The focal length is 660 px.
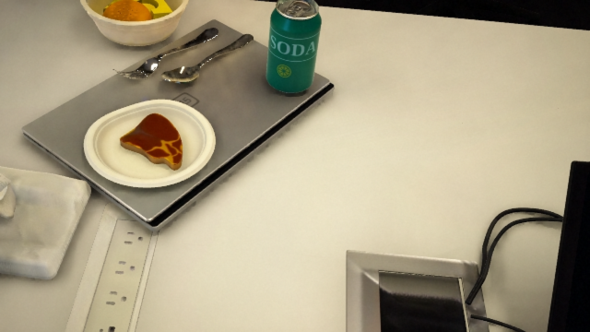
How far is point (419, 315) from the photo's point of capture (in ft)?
2.251

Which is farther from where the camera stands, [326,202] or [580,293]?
[326,202]

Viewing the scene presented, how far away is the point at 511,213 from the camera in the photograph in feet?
2.621

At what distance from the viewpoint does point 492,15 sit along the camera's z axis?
8.297 ft

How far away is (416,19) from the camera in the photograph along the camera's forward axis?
3.547 ft

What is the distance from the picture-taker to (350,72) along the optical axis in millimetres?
967

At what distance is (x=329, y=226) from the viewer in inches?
29.94

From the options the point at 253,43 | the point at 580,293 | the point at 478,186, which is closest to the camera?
the point at 580,293

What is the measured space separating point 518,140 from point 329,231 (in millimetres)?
318

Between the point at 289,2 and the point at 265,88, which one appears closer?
the point at 289,2

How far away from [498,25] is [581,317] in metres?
0.611

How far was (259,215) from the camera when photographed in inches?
30.04

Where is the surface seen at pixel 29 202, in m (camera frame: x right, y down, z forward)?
(-0.291, 0.040, 0.723)

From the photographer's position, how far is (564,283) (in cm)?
60.8

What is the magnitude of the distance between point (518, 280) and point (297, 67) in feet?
1.226

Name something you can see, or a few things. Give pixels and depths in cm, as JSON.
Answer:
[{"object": "toy steak", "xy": [169, 144], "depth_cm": 78.4}, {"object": "green soda can", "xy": [291, 21], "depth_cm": 80.8}, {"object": "silver utensil", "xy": [191, 75], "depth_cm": 89.8}, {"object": "silver fork", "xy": [209, 32], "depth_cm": 97.1}, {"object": "white package", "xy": [44, 244], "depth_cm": 68.8}, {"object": "white plate", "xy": [194, 140], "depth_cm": 80.8}]

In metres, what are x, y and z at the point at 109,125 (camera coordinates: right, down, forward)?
(-0.227, -0.049, 0.804)

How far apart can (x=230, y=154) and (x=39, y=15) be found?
0.428m
